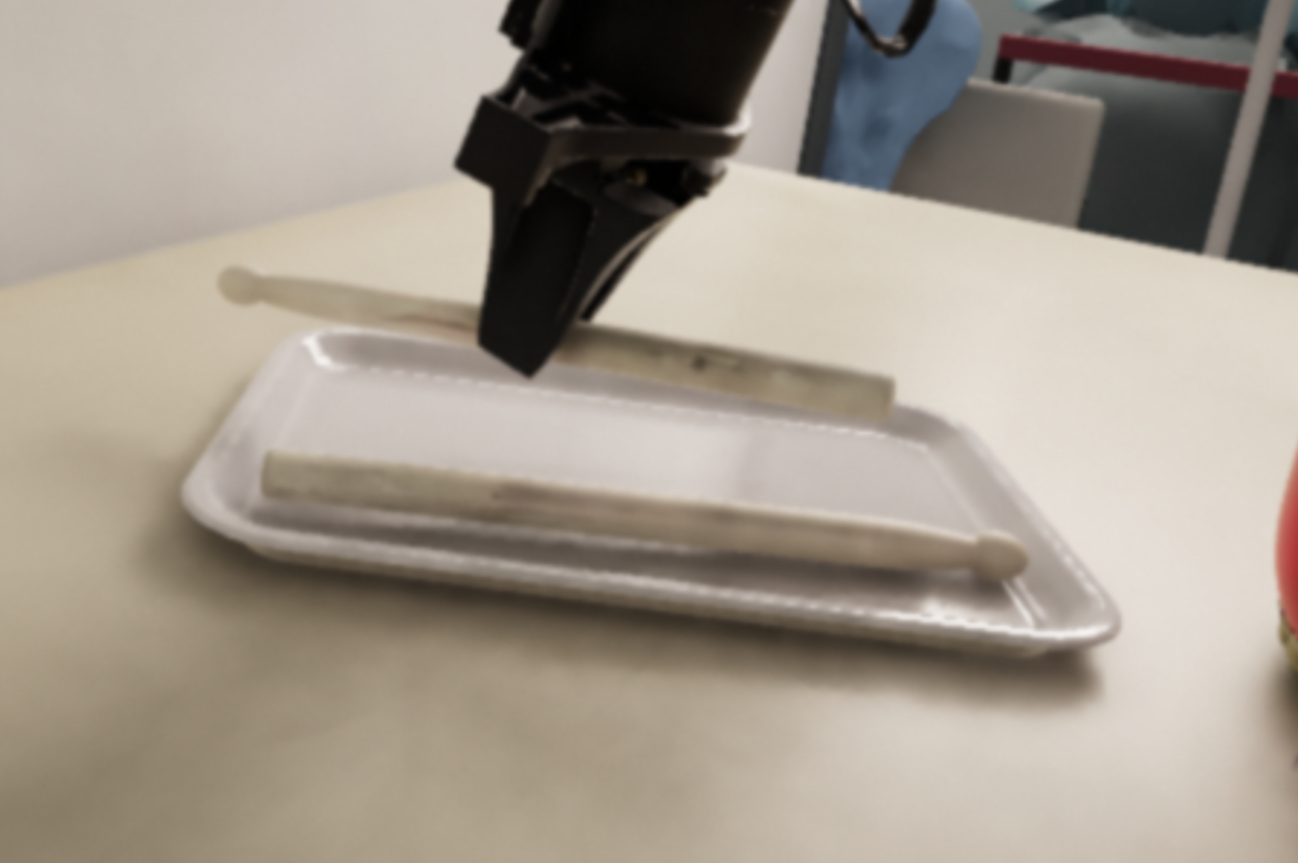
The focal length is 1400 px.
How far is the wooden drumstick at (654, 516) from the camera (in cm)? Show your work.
Actual span ≈ 22.5 cm
Edges: (261, 472), (1028, 559)
Span in pixels = √((1028 − 261)² + (559 − 472)²) = 772 px
Depth = focal length × actual span / span in pixels = 1400 × 22.5 / 772 = 40.8 cm
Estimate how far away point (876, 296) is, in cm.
77.4
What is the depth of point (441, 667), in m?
0.34
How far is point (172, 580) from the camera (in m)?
0.36
